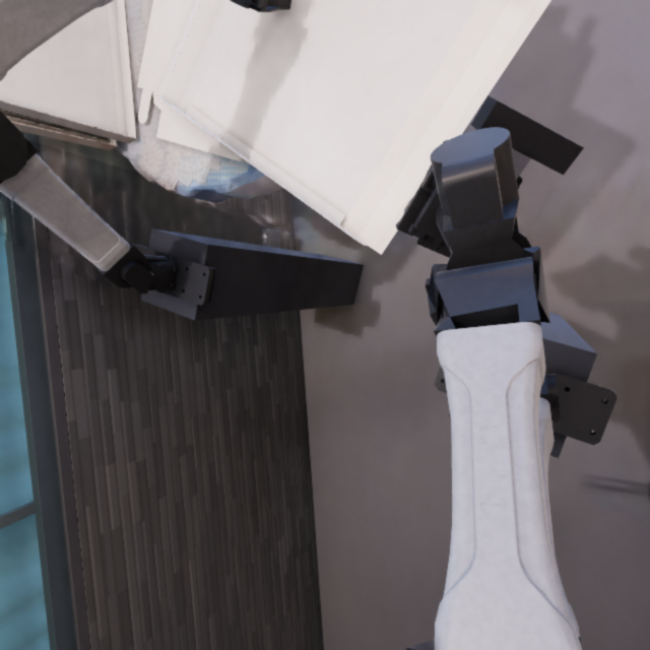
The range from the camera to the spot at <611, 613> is 121 centimetres.
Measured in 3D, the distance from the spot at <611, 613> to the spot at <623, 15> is 162 centimetres.
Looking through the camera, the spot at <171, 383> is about 101 centimetres away.
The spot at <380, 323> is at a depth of 144 centimetres.
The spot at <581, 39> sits 113 centimetres from the camera.
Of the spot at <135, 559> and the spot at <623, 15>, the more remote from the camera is the spot at <623, 15>.
